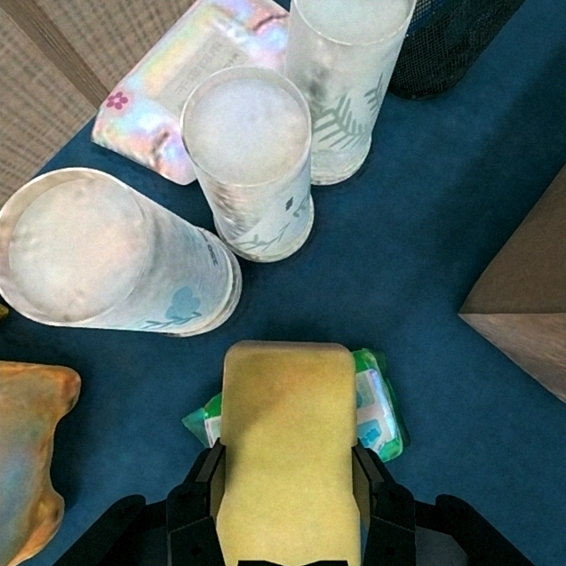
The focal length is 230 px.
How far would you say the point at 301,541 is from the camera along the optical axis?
0.380ft

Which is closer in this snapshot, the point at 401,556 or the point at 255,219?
the point at 401,556

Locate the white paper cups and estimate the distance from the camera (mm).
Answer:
[271,217], 117 mm

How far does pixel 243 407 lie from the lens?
4.84 inches

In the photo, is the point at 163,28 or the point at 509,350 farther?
the point at 163,28

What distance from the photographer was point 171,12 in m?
0.674

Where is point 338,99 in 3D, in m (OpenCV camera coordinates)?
(0.028, -0.093, 0.119)

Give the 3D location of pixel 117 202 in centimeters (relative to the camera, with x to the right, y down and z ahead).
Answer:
(-5.9, -2.9, 8.3)

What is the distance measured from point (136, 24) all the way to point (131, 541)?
3.383ft

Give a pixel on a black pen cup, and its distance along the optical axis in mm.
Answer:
(444, 61), 163 mm

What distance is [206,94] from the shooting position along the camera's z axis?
0.100 m

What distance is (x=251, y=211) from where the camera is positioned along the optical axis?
0.109m

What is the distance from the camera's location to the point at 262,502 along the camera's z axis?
0.118m

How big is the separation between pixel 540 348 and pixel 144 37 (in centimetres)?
106.6

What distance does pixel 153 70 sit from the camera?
0.172m

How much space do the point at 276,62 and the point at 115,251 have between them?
0.617 feet

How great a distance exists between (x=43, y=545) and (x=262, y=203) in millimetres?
240

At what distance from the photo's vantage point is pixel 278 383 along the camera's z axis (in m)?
0.124

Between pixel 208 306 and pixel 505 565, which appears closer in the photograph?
pixel 505 565
